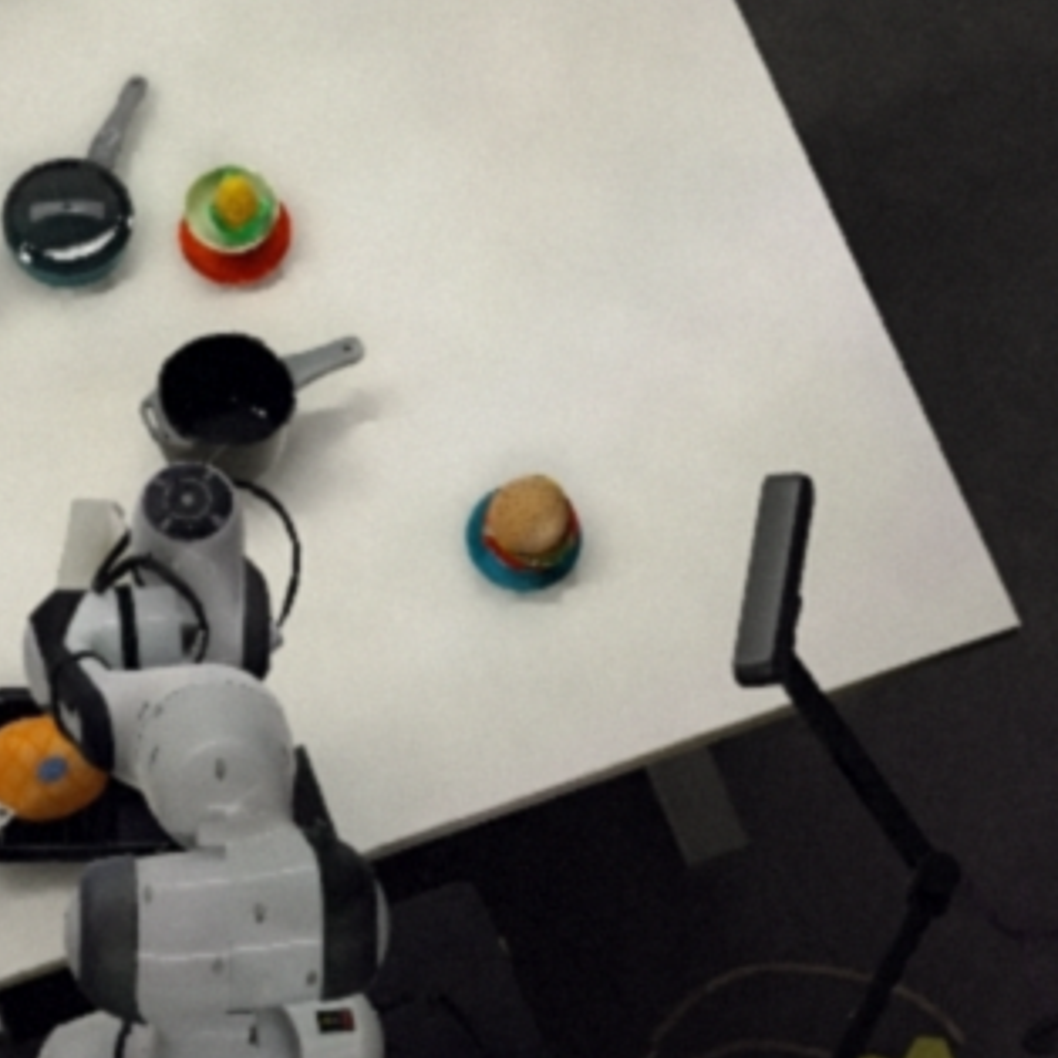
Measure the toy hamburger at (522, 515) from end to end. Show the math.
Real size ≈ 7.7 cm
Endpoints: (498, 491), (562, 555)
Apparent size = sqrt((562 - 498)^2 + (555 - 491)^2) = 91 px
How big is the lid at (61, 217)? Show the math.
Real size ≈ 11.5 cm
Endpoints: (0, 217), (134, 217)
Apparent size = 134 - 0 = 134 px
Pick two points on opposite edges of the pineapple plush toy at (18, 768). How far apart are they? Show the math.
Real size ≈ 7.9 cm
Endpoints: (2, 728), (40, 818)
Apparent size = sqrt((40 - 2)^2 + (818 - 728)^2) = 98 px
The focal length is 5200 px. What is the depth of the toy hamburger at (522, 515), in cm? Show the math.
Depth = focal length * real size / apparent size = 5200 * 7.7 / 91 = 440.0 cm
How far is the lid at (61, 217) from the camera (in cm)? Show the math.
Depth = focal length * real size / apparent size = 5200 * 11.5 / 134 = 446.3 cm
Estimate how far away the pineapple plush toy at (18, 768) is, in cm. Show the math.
Depth = focal length * real size / apparent size = 5200 * 7.9 / 98 = 419.2 cm
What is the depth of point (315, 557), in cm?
438.5
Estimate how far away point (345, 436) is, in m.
4.436
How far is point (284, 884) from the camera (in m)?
3.500
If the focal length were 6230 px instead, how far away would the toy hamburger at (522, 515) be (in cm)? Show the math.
Depth = focal length * real size / apparent size = 6230 * 7.7 / 91 = 527.2 cm
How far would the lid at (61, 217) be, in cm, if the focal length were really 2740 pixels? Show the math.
Depth = focal length * real size / apparent size = 2740 * 11.5 / 134 = 235.1 cm
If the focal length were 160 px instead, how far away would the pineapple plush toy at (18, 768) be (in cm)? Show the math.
Depth = focal length * real size / apparent size = 160 * 7.9 / 98 = 12.9 cm
